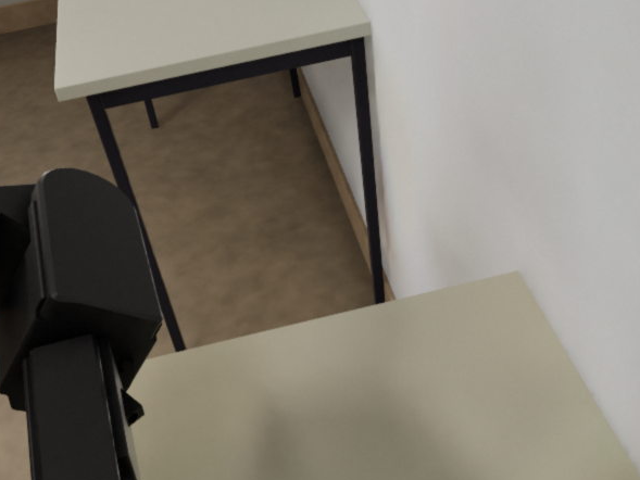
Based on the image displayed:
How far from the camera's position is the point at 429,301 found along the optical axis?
3.090 feet

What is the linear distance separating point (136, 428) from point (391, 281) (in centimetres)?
106.5

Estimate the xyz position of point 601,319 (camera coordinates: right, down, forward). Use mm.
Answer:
(236, 67, 760)

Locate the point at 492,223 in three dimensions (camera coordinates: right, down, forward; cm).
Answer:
(19.5, -1.9, 101.9)

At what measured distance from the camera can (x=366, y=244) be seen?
203.9cm

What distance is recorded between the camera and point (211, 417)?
859 millimetres

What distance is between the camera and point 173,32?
4.929 feet

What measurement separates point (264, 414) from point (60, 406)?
328 mm

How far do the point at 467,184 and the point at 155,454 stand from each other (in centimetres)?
49.3

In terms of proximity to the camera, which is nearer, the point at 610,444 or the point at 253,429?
the point at 610,444

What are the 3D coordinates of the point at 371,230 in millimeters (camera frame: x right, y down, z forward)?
(101, -19, 1788)

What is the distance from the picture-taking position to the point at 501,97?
88.5 centimetres

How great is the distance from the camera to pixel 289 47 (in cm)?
144.2

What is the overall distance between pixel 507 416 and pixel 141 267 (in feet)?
1.21

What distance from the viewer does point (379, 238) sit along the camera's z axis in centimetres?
180.9

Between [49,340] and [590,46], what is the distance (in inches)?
17.04

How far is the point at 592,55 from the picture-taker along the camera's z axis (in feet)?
2.15

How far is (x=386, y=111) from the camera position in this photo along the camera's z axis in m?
1.50

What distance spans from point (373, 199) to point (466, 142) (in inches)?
26.95
